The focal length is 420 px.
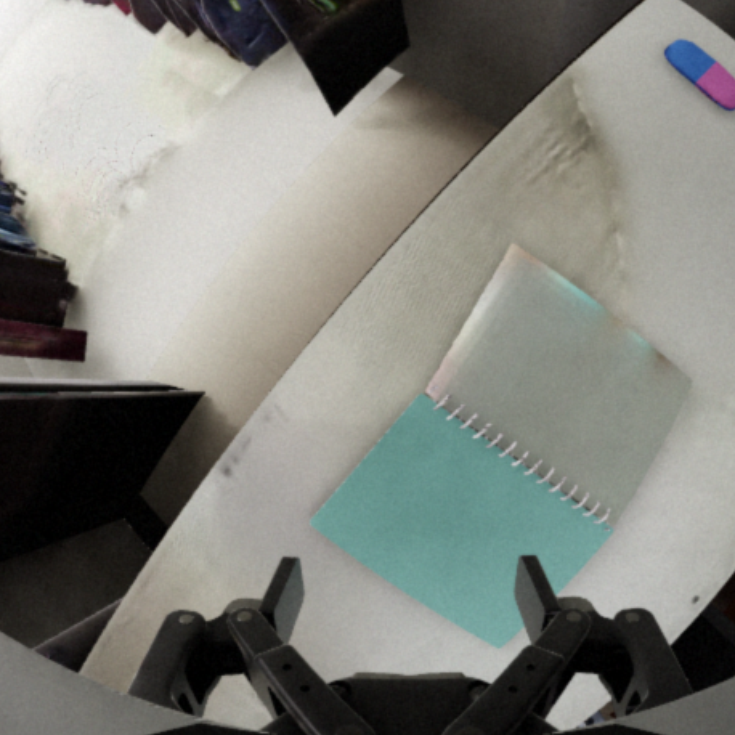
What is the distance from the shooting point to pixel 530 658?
0.274 ft

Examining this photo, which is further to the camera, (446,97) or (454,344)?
(446,97)

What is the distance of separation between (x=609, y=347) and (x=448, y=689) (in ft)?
0.823

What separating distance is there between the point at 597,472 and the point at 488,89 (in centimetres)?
160.4

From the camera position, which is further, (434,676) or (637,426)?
(637,426)

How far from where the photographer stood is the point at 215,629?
4.31 inches

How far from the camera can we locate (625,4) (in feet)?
3.106

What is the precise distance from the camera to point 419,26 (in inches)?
48.07

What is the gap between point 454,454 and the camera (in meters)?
0.277

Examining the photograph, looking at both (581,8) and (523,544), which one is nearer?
(523,544)

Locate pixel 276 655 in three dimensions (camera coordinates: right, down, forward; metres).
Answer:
(-0.026, 0.075, 0.091)

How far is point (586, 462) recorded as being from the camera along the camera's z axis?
0.848ft

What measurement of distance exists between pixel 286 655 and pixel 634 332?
28.7 centimetres

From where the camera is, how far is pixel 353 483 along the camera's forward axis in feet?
0.947

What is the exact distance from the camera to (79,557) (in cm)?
140.4

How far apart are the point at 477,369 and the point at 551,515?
118 millimetres

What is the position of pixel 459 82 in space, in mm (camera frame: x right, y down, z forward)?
(352, -1177, 1412)
